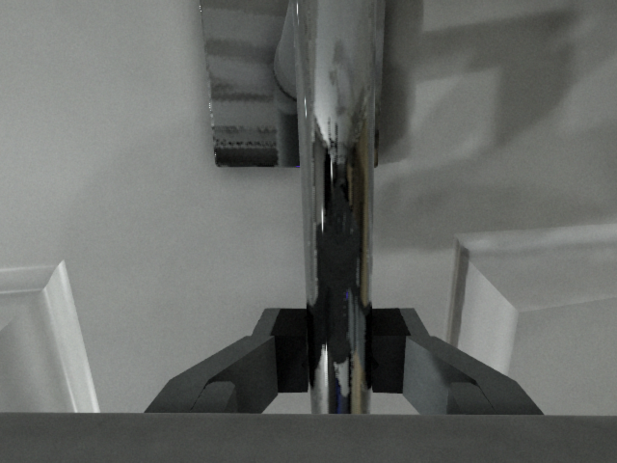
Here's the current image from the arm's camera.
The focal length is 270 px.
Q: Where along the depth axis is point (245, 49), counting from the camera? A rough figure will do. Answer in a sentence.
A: In this image, the depth of point (245, 49) is roughly 10 centimeters.
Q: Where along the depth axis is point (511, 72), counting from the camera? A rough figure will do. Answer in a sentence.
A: In this image, the depth of point (511, 72) is roughly 12 centimeters.
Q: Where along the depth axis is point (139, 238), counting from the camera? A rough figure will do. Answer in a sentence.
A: In this image, the depth of point (139, 238) is roughly 12 centimeters.
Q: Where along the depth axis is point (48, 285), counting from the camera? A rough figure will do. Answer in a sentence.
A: In this image, the depth of point (48, 285) is roughly 12 centimeters.
